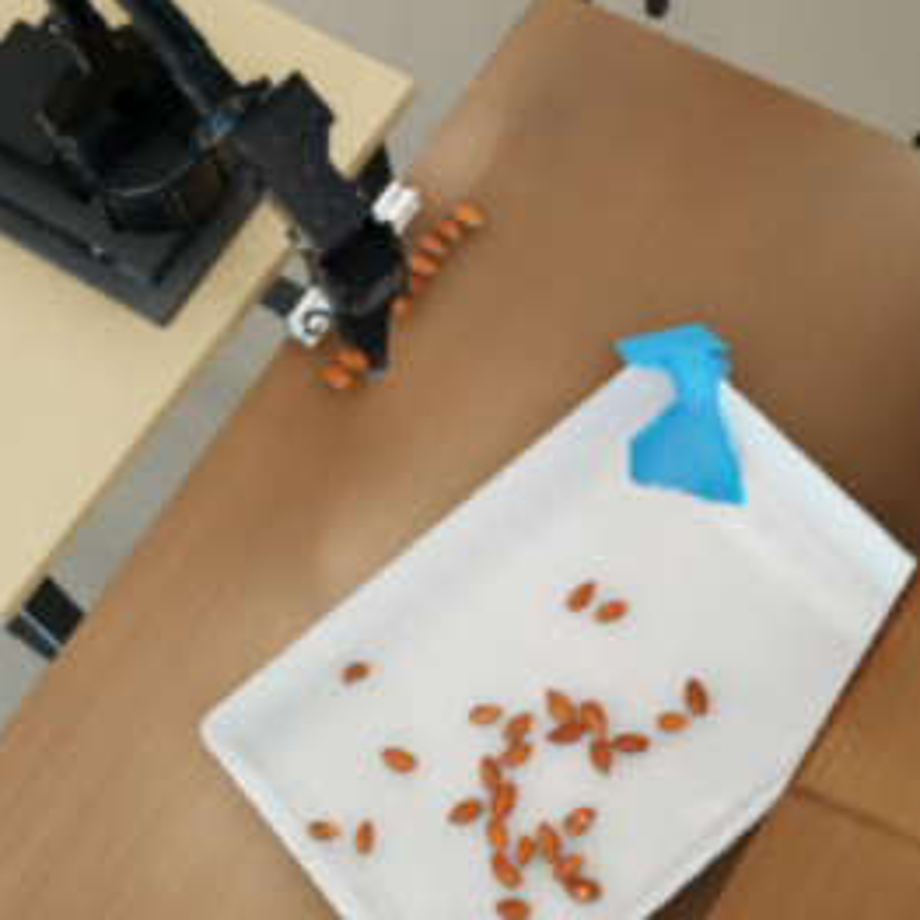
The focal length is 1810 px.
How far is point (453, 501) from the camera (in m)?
1.121
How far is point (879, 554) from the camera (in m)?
1.035
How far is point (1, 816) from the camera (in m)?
1.089
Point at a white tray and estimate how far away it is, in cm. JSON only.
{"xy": [736, 533], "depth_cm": 107.9}
